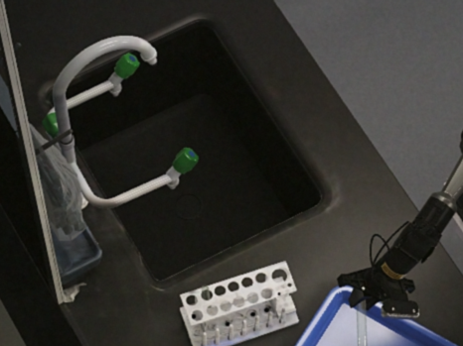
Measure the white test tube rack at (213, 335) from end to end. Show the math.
Actual size ≈ 24.5 cm
Edge pixels: (185, 326), (295, 290)
Apparent size = √((295 − 185)² + (326 − 290)²) = 116 px
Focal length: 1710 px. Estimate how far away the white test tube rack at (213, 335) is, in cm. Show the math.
Depth = focal length × actual size ÷ apparent size = 1710 × 24.5 ÷ 116 = 361.2 cm
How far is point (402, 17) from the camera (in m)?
4.77
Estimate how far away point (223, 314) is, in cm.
342.2
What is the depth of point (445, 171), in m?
4.57
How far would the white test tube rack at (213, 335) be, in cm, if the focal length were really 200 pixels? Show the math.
Depth = focal length × actual size ÷ apparent size = 200 × 24.5 ÷ 116 = 42.2 cm
